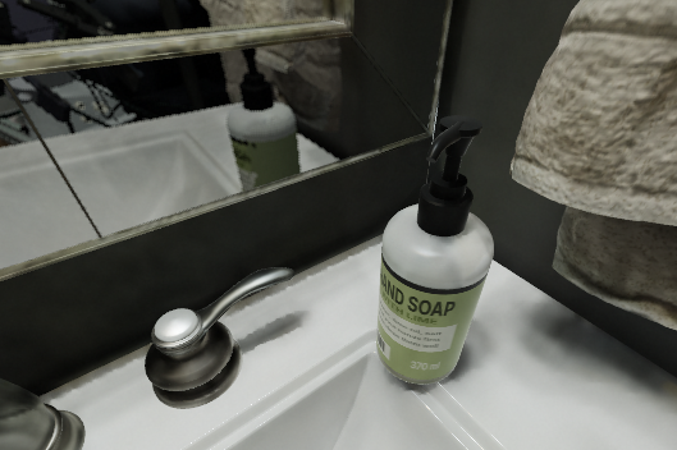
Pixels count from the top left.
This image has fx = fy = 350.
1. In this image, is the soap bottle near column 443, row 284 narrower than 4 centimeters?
no
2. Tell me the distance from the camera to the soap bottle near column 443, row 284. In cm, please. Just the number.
19.3
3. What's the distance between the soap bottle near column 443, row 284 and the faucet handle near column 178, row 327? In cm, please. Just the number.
17.2
